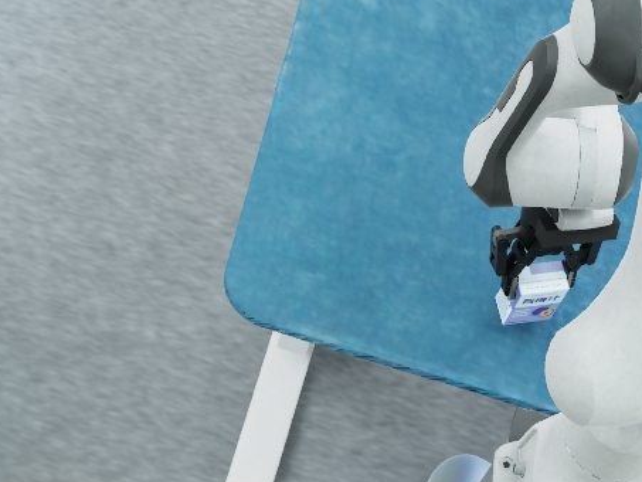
Of the pair the point at (519, 295) and the point at (611, 363), the one farther out is the point at (519, 295).
Judging by eye, the point at (581, 441) is 197 cm from the camera.
The distance of the point at (612, 202) from the point at (519, 295) is about 27 cm.
The range from the camera to the point at (522, 474) is 209 cm.
